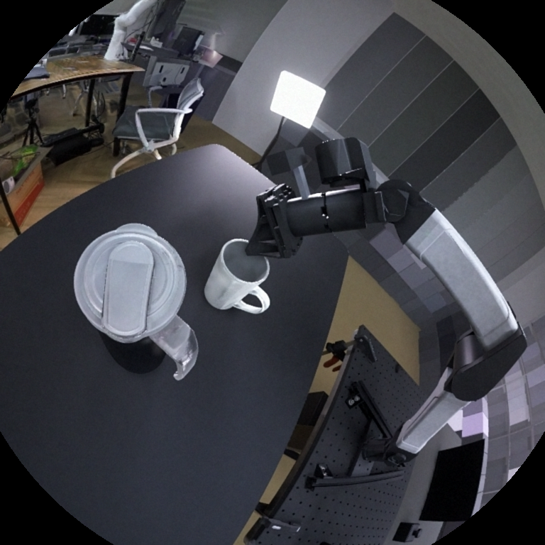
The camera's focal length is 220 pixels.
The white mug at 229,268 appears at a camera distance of 41.6 cm.
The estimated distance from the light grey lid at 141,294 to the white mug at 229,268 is 29.2 cm.
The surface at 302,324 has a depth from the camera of 49.8 cm.
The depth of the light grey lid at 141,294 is 12.5 cm.
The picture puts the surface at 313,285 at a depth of 58.9 cm.
